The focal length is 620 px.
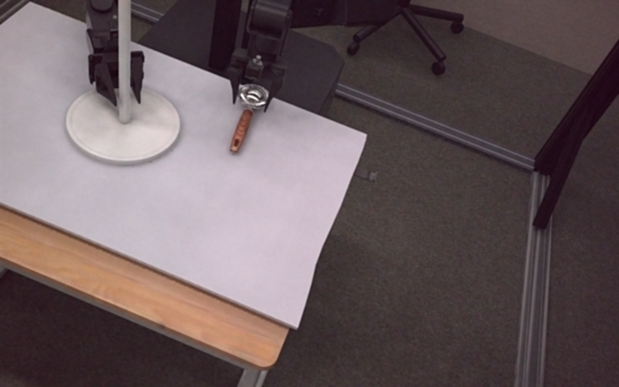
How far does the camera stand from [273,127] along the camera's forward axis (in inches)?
50.77

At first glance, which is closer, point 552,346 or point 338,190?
point 338,190

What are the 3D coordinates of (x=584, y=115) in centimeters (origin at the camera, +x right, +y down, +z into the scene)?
(90.8, -25.6, 205.9)

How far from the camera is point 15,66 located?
124.0cm

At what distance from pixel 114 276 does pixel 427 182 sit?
1.371 m

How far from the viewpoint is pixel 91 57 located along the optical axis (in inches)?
45.18

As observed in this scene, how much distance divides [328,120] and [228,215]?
351 mm

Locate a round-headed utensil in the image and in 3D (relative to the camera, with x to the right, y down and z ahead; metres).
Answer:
(243, 128), at (-0.132, -0.129, 1.240)

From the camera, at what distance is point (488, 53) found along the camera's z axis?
9.146ft

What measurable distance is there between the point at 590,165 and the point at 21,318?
205.4cm

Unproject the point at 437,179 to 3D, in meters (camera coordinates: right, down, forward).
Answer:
(0.448, -0.050, 2.184)

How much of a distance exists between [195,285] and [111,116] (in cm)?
39.9

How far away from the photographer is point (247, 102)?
4.254ft

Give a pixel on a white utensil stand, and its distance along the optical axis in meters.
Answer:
[133, 141], 1.167 meters

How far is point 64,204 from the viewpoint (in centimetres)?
105.5

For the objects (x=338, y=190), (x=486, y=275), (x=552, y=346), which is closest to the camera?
(x=338, y=190)

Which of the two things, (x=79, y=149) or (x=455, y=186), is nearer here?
(x=79, y=149)

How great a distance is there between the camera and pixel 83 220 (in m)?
1.043

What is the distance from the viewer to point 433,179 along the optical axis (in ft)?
7.148
